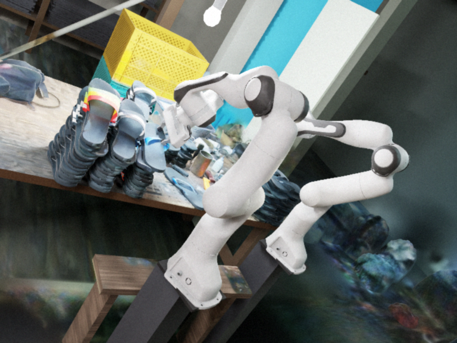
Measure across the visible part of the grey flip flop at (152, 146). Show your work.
True size ≈ 10.1 cm
Opposite edges: (142, 145), (167, 149)
Size in the image = sqrt((167 - 142)^2 + (149 - 145)^2) = 25 px
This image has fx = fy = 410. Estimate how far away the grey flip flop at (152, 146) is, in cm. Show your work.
Depth = focal length * true size / size in the image = 410 * 10.1 / 25 = 165.6 cm
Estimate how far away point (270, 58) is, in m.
2.604
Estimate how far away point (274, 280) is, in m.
1.943
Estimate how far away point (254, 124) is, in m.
2.660
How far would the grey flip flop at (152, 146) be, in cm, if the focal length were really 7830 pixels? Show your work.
Depth = focal length * true size / size in the image = 7830 * 10.1 / 25 = 3163.3 cm
